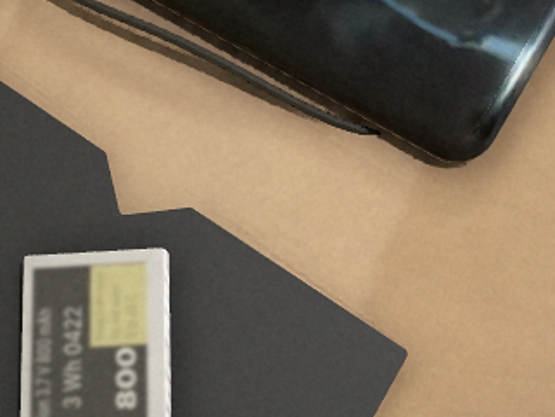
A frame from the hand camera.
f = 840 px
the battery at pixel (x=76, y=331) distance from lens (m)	0.197
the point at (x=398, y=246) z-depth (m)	0.202
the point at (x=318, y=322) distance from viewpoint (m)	0.197
